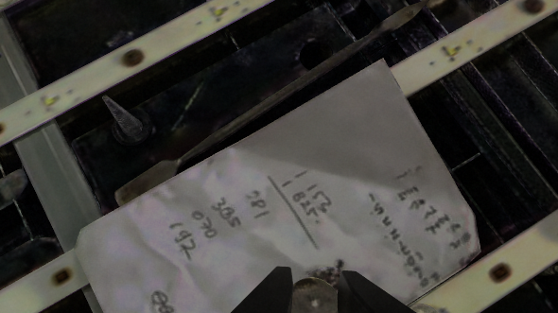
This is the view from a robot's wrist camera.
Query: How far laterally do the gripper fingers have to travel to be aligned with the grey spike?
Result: Left: 7.7cm
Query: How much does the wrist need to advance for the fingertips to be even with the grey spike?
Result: 7.9cm
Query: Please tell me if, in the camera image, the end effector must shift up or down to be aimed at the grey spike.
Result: Up
